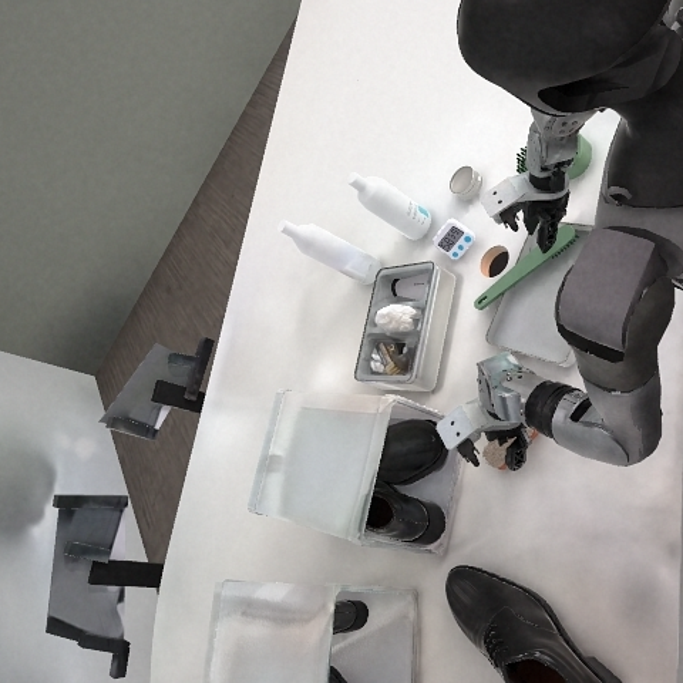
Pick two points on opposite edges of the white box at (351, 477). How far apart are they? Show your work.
True size ≈ 20.5 cm
Edges: (344, 537), (363, 394)
Size in the image = sqrt((363 - 344)^2 + (537 - 394)^2) = 144 px
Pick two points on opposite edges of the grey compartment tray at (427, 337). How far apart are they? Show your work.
True size ≈ 22.9 cm
Edges: (392, 389), (417, 263)
Size in the image = sqrt((417 - 392)^2 + (389 - 263)^2) = 128 px
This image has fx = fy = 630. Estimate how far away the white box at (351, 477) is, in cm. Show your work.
Distance from the camera = focal length * true size / size in the image = 630 * 20.5 / 144 = 89.7 cm
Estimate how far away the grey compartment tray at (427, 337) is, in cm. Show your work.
Distance from the camera = focal length * true size / size in the image = 630 * 22.9 / 128 = 112.7 cm
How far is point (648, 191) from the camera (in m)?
0.467
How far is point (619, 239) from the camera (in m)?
0.486
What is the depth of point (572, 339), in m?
0.564
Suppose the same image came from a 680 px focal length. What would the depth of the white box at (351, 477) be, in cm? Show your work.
Distance from the camera = focal length * true size / size in the image = 680 * 20.5 / 144 = 96.8 cm
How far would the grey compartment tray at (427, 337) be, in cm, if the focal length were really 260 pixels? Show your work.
Distance from the camera = focal length * true size / size in the image = 260 * 22.9 / 128 = 46.5 cm
